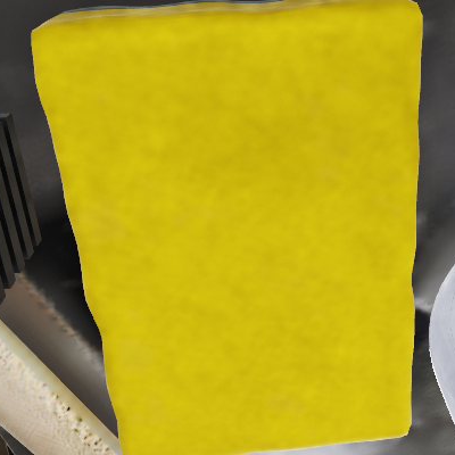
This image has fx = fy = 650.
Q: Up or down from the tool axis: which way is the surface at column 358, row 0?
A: up
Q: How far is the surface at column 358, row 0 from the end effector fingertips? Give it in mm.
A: about 31 millimetres
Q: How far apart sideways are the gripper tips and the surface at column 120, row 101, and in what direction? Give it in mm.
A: 28 millimetres left
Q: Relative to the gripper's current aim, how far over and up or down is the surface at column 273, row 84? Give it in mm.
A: 1 millimetre right, then 5 millimetres up
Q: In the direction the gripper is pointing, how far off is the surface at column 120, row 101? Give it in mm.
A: about 15 millimetres
